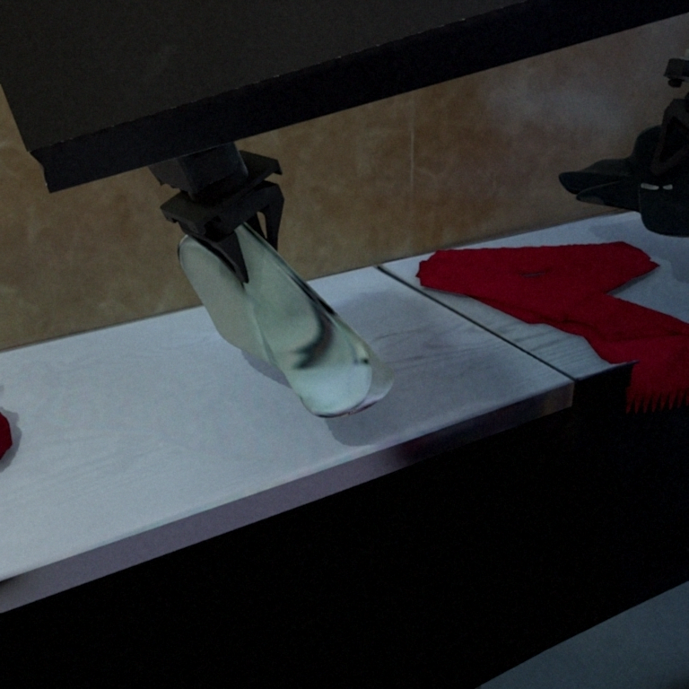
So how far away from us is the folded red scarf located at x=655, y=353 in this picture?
The folded red scarf located at x=655, y=353 sits about 88.5 centimetres away.
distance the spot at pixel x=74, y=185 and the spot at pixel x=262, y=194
It comes to 36.0 centimetres.
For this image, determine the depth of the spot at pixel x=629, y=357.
87.7 centimetres or so.
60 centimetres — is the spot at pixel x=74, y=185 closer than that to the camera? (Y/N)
Y.
